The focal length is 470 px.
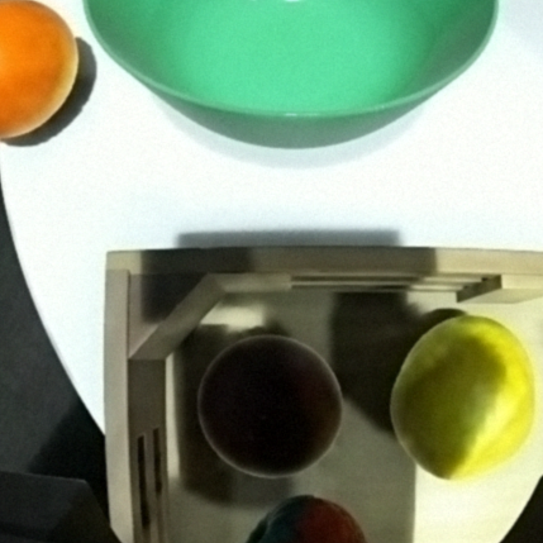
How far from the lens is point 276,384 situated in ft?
0.473

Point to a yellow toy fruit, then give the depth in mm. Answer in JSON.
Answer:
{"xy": [486, 382], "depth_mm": 135}

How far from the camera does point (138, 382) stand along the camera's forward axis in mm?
159

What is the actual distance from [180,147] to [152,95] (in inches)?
1.41

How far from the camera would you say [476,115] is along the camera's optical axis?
0.218 m

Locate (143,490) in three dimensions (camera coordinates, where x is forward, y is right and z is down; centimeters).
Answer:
(15.8, -4.9, 8.1)

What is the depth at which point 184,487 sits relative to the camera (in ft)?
0.612

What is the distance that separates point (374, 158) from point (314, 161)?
0.028 m

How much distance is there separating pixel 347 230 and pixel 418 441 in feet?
0.326

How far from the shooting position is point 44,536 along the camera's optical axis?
3.9 cm

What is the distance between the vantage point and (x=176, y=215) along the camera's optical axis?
214 millimetres

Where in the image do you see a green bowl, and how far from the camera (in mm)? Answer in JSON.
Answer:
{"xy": [341, 32], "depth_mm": 224}

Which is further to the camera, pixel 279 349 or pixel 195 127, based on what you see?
pixel 195 127

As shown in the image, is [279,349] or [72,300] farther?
[72,300]

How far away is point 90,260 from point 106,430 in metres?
0.095

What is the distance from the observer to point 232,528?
182 mm

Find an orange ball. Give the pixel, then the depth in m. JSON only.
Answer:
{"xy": [17, 42], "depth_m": 0.167}

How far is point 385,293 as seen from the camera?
198 mm

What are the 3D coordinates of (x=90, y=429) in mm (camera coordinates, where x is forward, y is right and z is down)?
(909, -388, 328)

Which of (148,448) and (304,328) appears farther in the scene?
(304,328)
